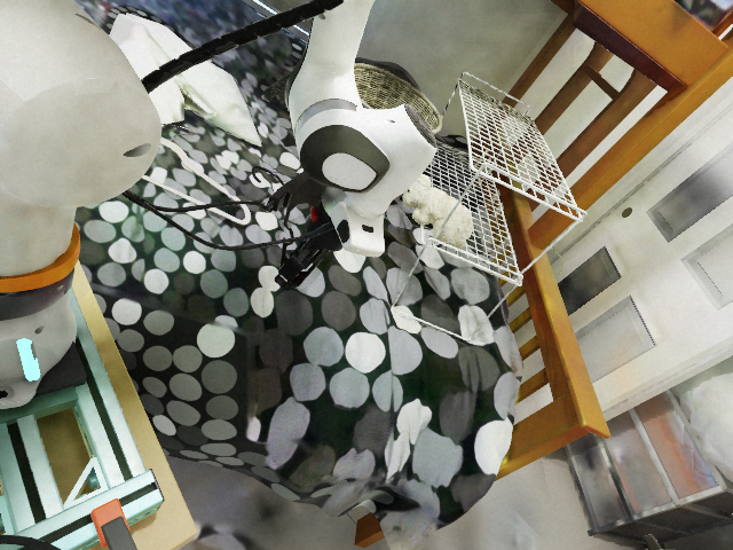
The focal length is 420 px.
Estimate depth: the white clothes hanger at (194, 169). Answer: about 88.2 centimetres
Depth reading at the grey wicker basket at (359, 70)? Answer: about 110.0 centimetres
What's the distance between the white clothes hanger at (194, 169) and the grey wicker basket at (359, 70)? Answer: about 50.9 centimetres
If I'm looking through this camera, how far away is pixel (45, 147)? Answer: about 21.7 centimetres
